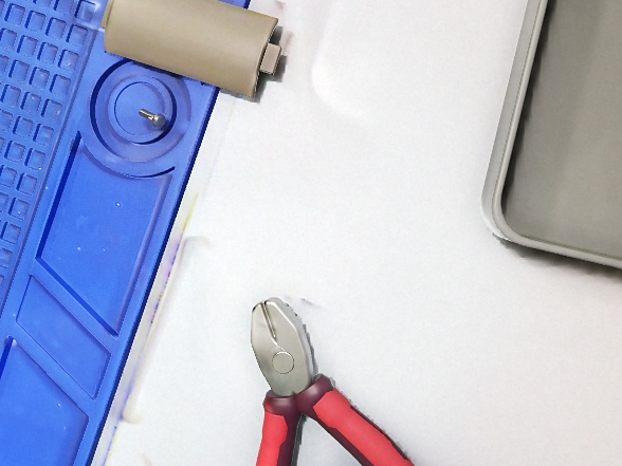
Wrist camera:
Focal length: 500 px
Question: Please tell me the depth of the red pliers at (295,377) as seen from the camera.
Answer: Roughly 17.7 cm from the viewpoint.

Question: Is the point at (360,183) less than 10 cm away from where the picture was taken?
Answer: No

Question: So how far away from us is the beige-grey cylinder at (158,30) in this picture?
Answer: Maybe 17.5 cm.

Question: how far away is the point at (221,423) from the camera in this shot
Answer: Maybe 19.4 cm.

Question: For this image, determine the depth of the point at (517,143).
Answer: The camera is 16.5 cm from the point at (517,143).

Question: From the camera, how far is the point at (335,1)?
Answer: I'd say 17.5 cm.

